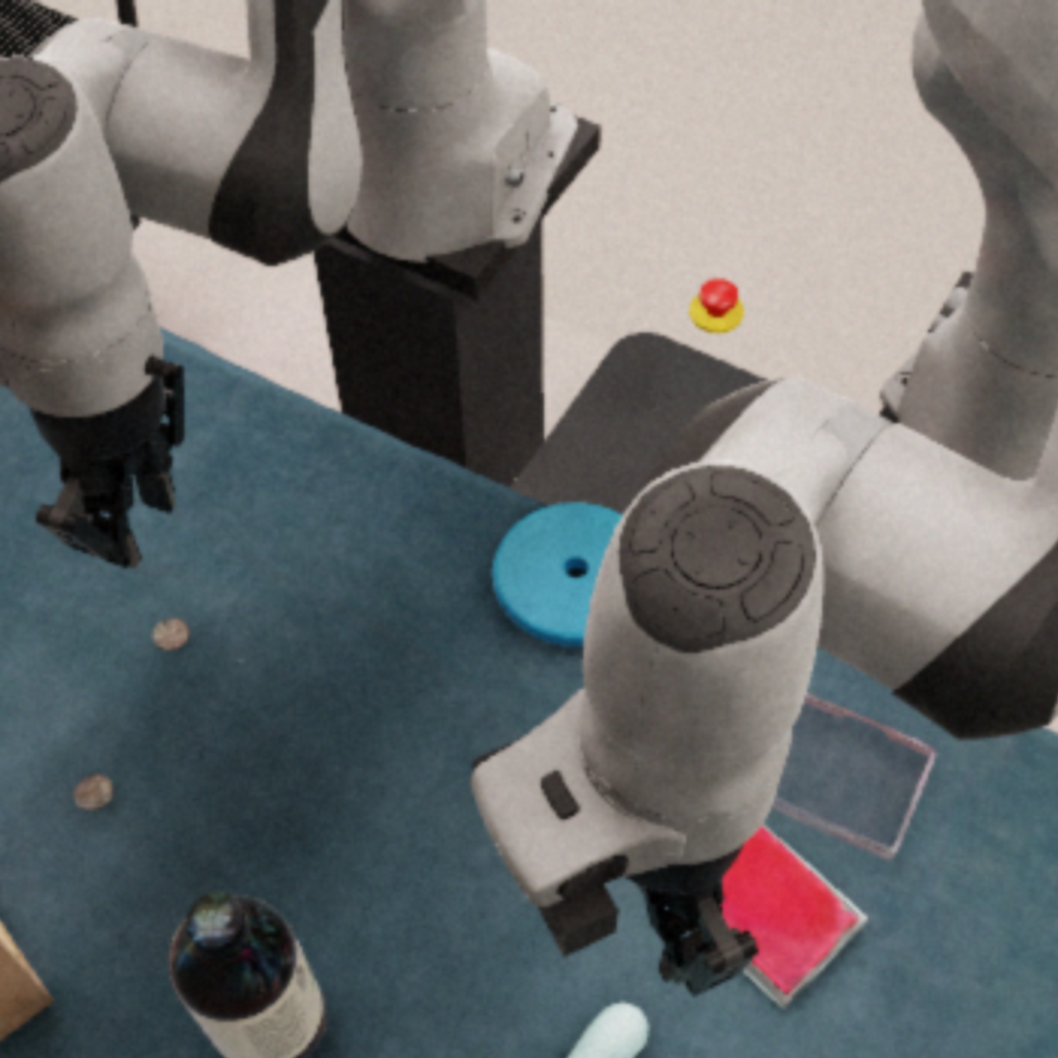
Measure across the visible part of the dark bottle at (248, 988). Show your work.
Actual size ≈ 6.4 cm
Opposite edges: (193, 1016), (304, 961)
Apparent size = √((304 - 193)² + (1016 - 961)²) = 124 px
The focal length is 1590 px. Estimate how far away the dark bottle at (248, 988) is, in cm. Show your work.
Depth = focal length × actual size / apparent size = 1590 × 6.4 / 124 = 82.1 cm
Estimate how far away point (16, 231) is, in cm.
74.8
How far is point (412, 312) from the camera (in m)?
1.32
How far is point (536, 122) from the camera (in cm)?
130.2
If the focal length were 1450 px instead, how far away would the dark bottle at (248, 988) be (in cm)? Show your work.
Depth = focal length × actual size / apparent size = 1450 × 6.4 / 124 = 74.8 cm
